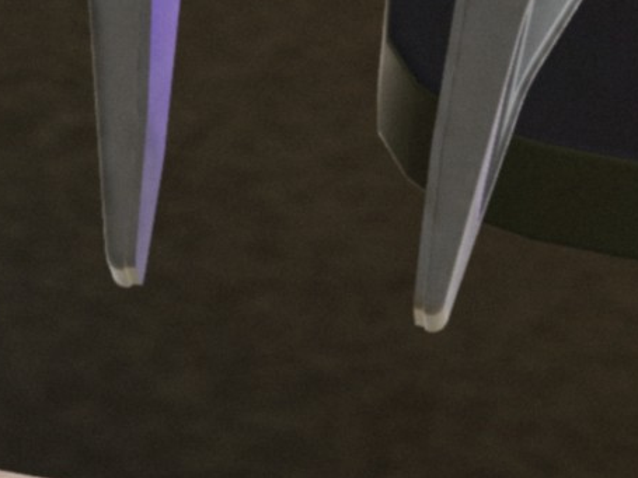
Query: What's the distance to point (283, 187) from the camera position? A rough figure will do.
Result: about 7 feet
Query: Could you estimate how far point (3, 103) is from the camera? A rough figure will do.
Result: about 7 feet
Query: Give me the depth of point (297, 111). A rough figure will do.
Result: about 7 feet
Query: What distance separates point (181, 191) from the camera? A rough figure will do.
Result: about 7 feet
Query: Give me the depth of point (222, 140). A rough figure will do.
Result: about 7 feet
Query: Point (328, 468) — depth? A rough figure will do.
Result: about 7 feet
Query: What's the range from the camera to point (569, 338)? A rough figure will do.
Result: about 7 feet
